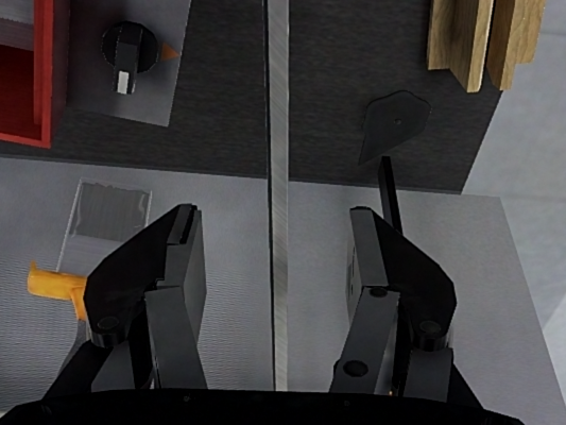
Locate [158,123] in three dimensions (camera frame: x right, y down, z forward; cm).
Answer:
(-8.1, -5.8, 45.0)

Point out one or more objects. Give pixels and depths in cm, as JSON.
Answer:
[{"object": "plate", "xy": [277, 254], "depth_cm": 18.6}]

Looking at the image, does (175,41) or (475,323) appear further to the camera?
(475,323)

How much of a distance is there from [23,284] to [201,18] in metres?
0.241

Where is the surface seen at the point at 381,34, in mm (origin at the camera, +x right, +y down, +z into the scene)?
(75, -135, 526)

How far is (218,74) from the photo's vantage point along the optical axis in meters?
0.552

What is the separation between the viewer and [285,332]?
0.213 m

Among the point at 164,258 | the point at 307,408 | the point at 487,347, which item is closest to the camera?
the point at 307,408

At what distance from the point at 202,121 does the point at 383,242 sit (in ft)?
1.416

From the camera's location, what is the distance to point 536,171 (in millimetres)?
1780

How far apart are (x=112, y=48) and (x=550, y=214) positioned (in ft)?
5.607

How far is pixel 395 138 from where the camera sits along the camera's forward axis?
59.8cm

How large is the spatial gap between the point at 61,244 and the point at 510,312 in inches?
14.44

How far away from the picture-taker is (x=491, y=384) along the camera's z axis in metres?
0.512

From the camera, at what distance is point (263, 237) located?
0.588 m

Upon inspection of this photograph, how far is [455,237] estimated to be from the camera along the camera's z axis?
24.15 inches

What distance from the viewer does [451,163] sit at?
0.619 metres

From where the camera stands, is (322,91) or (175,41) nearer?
(175,41)
